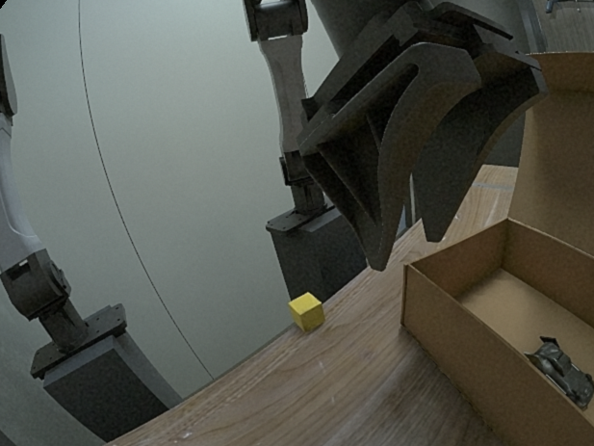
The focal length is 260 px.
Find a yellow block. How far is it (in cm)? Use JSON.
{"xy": [308, 304], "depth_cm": 23.1}
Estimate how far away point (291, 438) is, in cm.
13.4
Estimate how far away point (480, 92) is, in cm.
9.0
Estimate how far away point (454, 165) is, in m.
0.121
